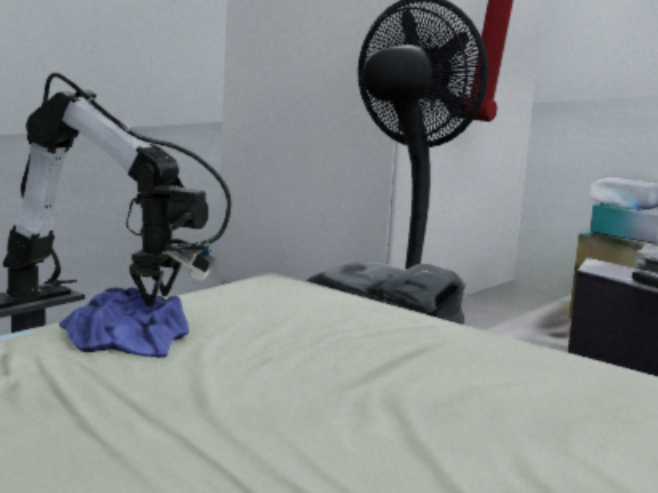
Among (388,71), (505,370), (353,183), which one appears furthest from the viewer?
(353,183)

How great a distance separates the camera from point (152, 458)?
4.418ft

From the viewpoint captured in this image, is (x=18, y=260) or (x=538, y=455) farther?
(x=18, y=260)

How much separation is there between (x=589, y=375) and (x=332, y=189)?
2046 mm

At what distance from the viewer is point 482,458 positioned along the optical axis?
1423mm

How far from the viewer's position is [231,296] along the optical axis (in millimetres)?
2181

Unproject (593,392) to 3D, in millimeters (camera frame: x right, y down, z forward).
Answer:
(467, 259, 1724)

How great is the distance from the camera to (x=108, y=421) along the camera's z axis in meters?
1.461

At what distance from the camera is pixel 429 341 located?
1.951m

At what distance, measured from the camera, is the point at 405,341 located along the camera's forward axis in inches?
76.35

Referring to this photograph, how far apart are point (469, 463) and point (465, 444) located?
67mm

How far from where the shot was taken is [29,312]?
6.570 ft

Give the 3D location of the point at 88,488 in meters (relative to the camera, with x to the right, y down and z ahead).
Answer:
(-0.313, 0.316, 1.252)

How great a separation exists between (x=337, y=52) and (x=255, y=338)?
6.477 ft

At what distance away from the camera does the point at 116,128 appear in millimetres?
1830

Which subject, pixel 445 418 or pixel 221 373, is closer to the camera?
pixel 445 418

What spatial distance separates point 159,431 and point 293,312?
0.684m
